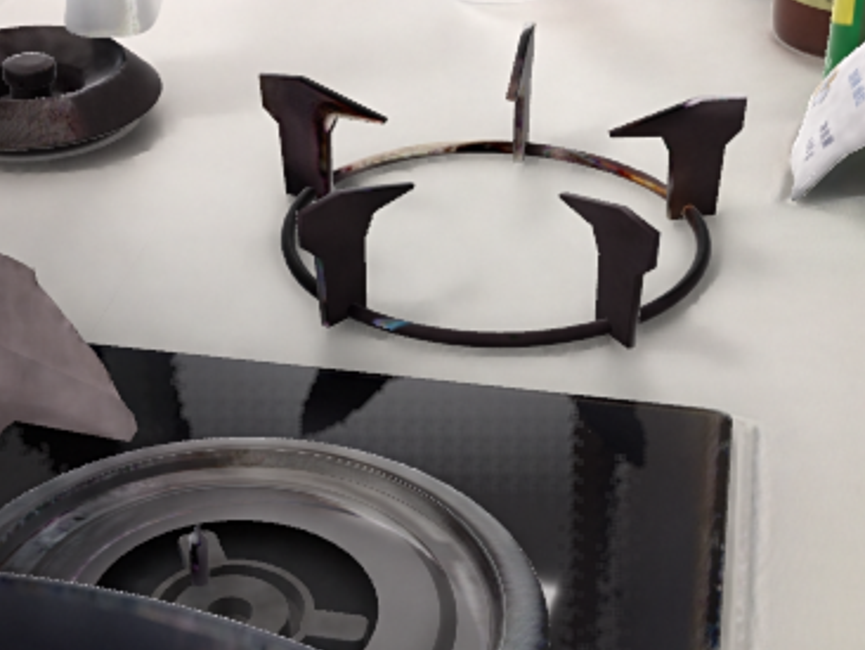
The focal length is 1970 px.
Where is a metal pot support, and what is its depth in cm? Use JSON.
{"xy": [620, 239], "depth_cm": 81.9}
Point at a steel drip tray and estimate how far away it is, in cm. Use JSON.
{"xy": [478, 596], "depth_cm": 68.2}
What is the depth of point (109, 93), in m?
1.016
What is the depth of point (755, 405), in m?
0.797
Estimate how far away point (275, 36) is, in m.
1.156
